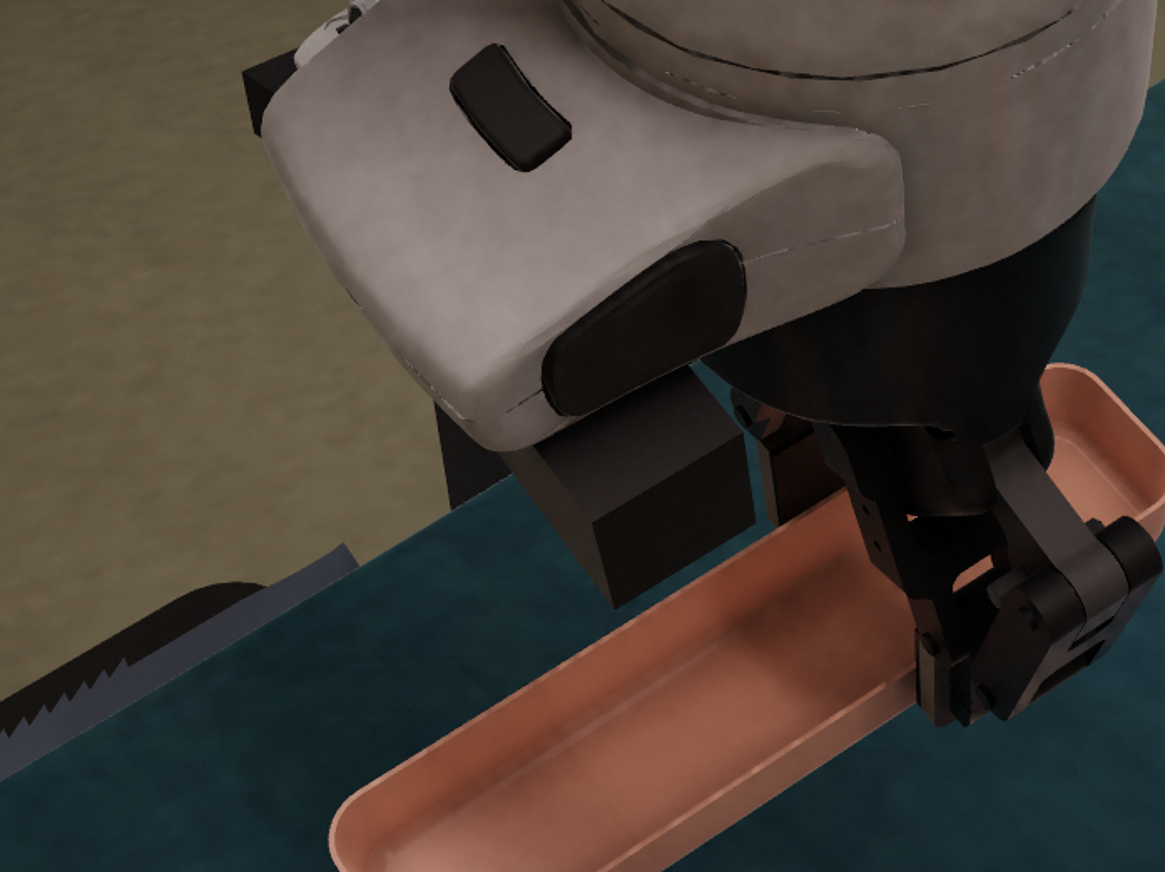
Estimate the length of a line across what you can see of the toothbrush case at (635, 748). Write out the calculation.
True size ≈ 4.8 cm
Edge pixels: (576, 653), (697, 846)
Size in pixels = √((697 − 576)² + (846 − 653)²) = 228 px
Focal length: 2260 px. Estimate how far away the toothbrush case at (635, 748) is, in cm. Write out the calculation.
Distance from the camera = focal length × true size ÷ size in pixels = 2260 × 4.8 ÷ 228 = 47.6 cm
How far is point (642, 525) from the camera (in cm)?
31.8
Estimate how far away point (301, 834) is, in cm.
58.7
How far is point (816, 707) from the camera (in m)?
0.492
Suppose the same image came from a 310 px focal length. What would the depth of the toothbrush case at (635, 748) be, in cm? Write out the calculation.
Distance from the camera = focal length × true size ÷ size in pixels = 310 × 4.8 ÷ 228 = 6.5 cm
